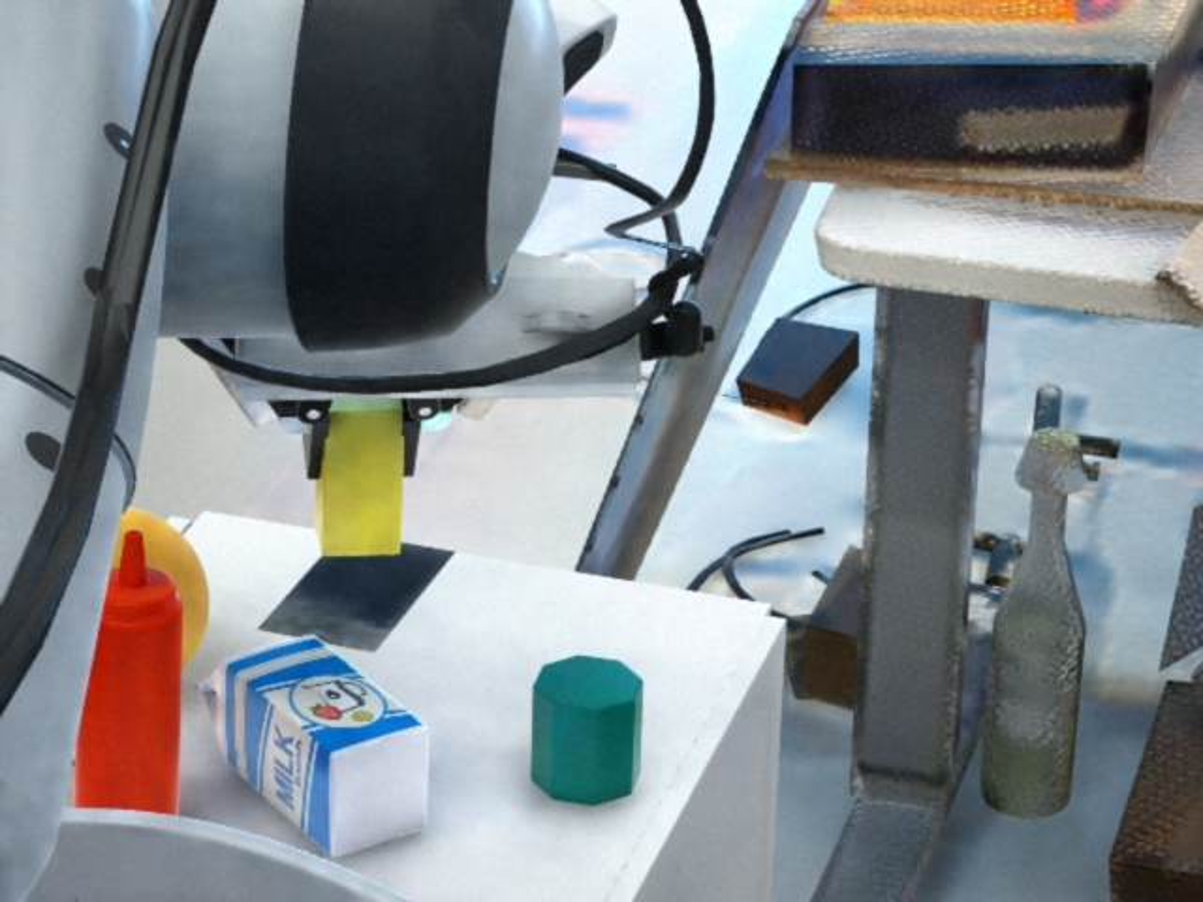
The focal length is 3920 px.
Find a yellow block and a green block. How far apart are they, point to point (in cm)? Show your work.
Yellow block: pixel (365, 461), depth ≈ 145.9 cm
Green block: pixel (594, 762), depth ≈ 137.3 cm
Offset in the image plane ≈ 13.5 cm
Depth offset = 145.9 − 137.3 = 8.6 cm
Straight-line distance = √(offset in the image plane² + depth offset²) = √(13.5² + 8.6²) = 16.0 cm
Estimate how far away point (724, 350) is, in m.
3.025
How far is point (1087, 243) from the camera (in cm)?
246.6
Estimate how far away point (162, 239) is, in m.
0.708
